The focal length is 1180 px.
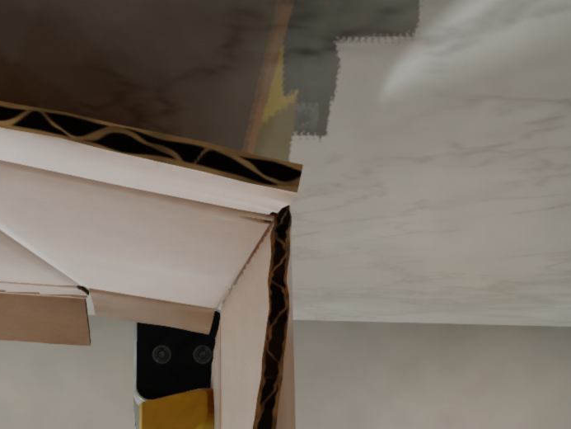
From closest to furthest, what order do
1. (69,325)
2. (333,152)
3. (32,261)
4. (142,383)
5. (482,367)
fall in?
(333,152), (32,261), (69,325), (142,383), (482,367)

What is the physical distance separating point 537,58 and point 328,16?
0.081 ft

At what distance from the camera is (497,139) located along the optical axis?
158mm

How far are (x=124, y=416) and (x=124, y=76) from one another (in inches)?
30.58

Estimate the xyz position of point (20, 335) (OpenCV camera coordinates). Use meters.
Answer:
(-0.111, 0.050, 0.491)

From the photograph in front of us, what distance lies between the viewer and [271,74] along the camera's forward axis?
4.94 inches

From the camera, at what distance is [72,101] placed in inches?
5.52

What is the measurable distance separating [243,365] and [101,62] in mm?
113

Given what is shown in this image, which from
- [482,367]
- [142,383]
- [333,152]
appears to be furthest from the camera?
[482,367]

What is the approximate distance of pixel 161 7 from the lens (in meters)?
0.103

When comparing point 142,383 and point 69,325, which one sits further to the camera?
point 142,383

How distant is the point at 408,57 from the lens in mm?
117

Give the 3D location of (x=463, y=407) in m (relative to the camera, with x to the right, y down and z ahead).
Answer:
(0.133, 0.144, 0.883)

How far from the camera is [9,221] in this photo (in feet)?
0.659

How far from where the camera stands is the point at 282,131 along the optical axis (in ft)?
0.511

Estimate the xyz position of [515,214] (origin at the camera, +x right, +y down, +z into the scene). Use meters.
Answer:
(0.045, 0.000, 0.233)

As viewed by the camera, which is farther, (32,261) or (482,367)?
(482,367)

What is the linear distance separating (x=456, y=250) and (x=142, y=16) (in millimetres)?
211

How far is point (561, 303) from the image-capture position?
536 millimetres

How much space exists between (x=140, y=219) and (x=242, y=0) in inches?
2.53

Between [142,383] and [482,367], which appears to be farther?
[482,367]

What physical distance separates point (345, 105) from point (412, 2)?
0.132 ft

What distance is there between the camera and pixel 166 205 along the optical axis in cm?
13.7
